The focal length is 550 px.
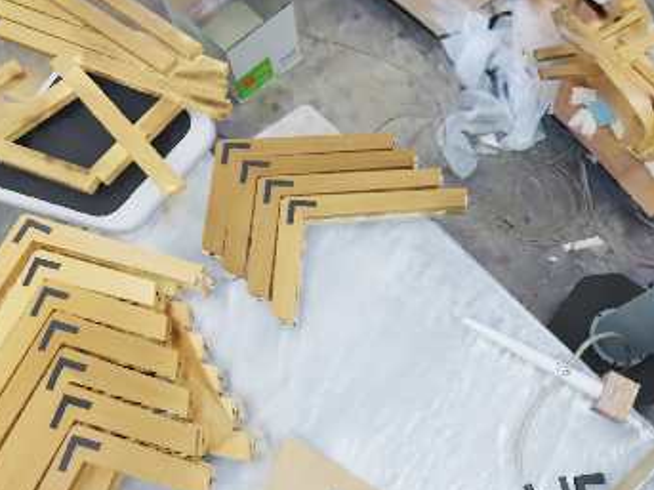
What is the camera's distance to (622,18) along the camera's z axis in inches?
84.20

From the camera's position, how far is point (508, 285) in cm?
205.8

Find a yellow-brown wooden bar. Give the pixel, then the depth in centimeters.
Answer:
(216, 235), 131.1 centimeters

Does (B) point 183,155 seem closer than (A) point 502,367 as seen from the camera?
No

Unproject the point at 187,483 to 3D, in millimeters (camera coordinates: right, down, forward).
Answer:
(-267, 459, 1060)

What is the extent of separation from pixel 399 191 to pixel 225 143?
0.45 metres

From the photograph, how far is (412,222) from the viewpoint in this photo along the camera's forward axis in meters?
1.35

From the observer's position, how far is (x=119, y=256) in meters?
1.25

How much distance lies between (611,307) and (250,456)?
4.840 feet

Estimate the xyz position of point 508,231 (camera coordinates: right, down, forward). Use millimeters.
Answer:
(719, -53, 2138)

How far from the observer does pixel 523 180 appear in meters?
2.22

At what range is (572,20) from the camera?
2.06m

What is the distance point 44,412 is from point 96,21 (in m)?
0.99

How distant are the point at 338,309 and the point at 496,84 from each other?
1.44 metres

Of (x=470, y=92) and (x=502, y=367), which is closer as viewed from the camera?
(x=502, y=367)

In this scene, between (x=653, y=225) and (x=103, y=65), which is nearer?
(x=103, y=65)

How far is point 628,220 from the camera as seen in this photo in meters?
2.13

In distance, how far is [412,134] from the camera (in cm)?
232.5
